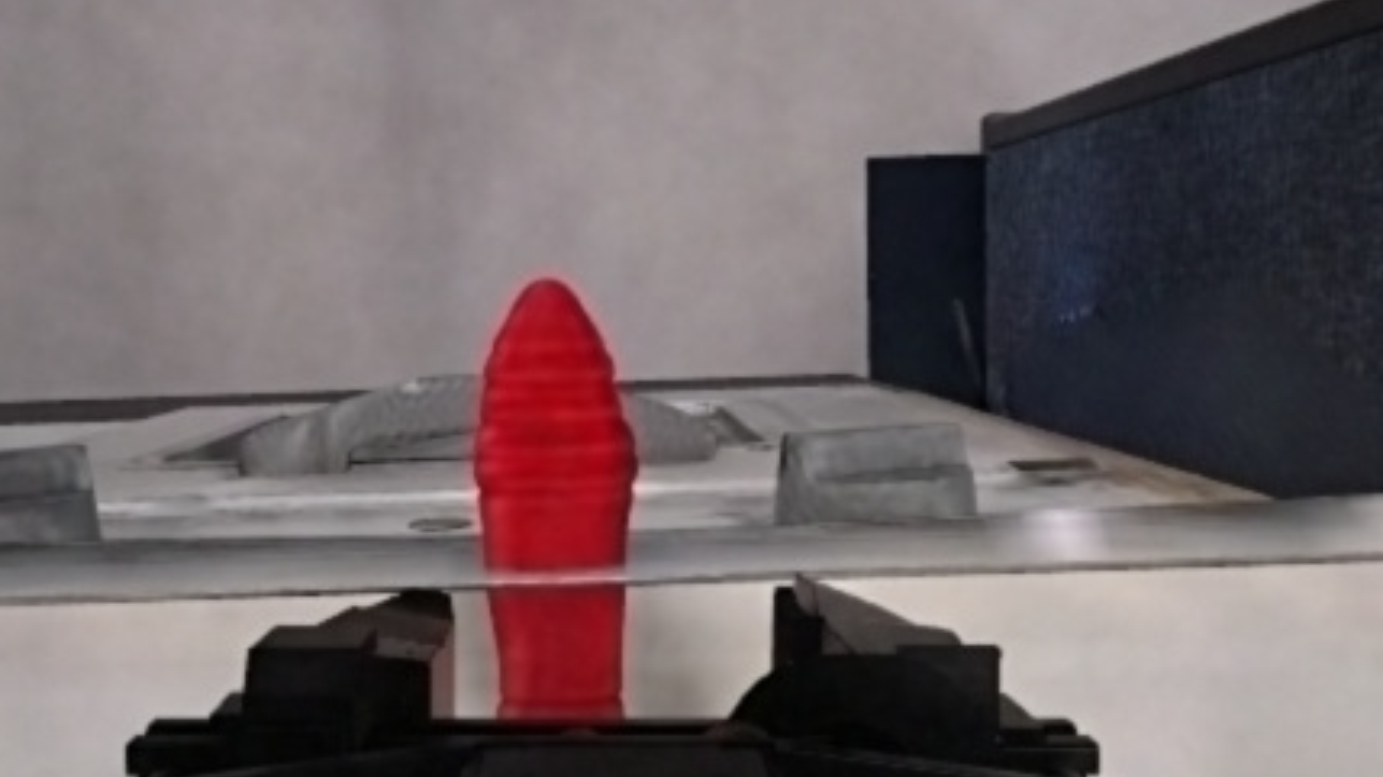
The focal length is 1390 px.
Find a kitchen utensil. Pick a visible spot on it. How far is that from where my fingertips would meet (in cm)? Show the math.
Where the fingertips would meet: at (611, 676), depth ≈ 18.9 cm
Kitchen utensil: at (572, 478), depth ≈ 20.1 cm
Forward = object depth - fingertip depth = 20.1 - 18.9 = 1.2 cm
Right of the fingertips ≈ -0.5 cm
Down from the fingertips ≈ -2.6 cm
Straight-line distance = √(forward² + right² + down²) = √(1.2² + (-0.5)² + (-2.6)²) = 2.9 cm
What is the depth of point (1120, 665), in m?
0.230
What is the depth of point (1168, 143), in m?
0.652
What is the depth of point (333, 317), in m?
0.900
